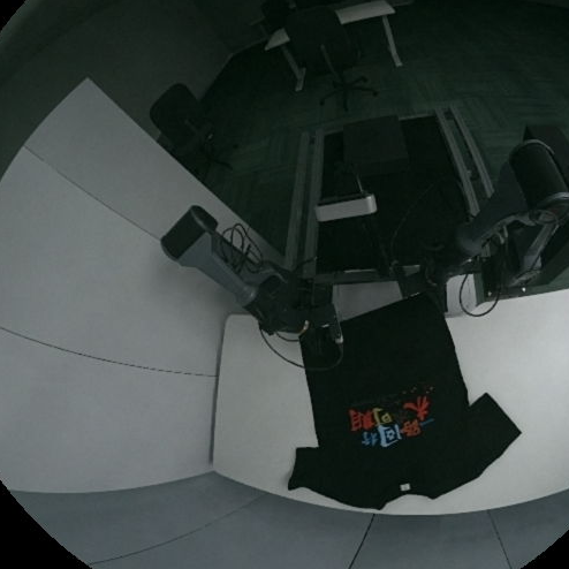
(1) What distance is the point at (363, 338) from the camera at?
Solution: Roughly 707 mm.
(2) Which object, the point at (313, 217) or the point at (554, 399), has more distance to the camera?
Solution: the point at (313, 217)
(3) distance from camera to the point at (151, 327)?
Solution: Somewhere near 728 mm.
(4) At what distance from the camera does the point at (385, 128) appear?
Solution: Close to 803 mm.
